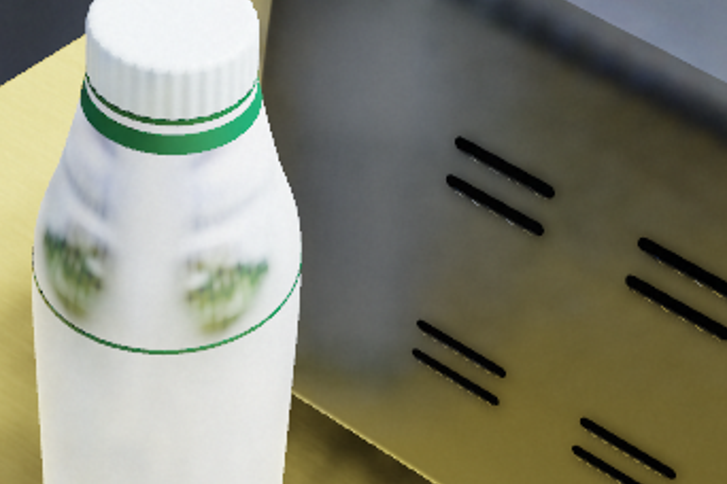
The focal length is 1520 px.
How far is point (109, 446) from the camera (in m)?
0.366
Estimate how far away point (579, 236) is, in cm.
35.8
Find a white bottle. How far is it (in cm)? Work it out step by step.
Position in the image: (198, 444)
Opposite edges: (34, 336), (295, 336)
Span in pixels = 295 − 34 = 261 px
True span ≈ 6.1 cm
Distance from the camera = focal length × true span / span in pixels = 1520 × 6.1 / 261 = 35.5 cm
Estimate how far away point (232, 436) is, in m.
0.374
